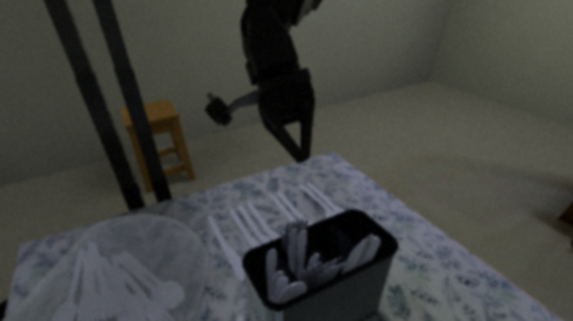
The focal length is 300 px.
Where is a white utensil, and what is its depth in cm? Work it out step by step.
Pixel: (288, 293)
Endpoints: (277, 298), (305, 284)
Apparent span = √((305 − 277)² + (298 − 284)²) = 31 px
Actual span ≈ 3.1 cm
Depth = focal length × actual span ÷ apparent span = 300 × 3.1 ÷ 31 = 30.0 cm
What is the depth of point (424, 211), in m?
1.705
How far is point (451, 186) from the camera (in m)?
1.879
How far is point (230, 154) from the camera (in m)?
2.277
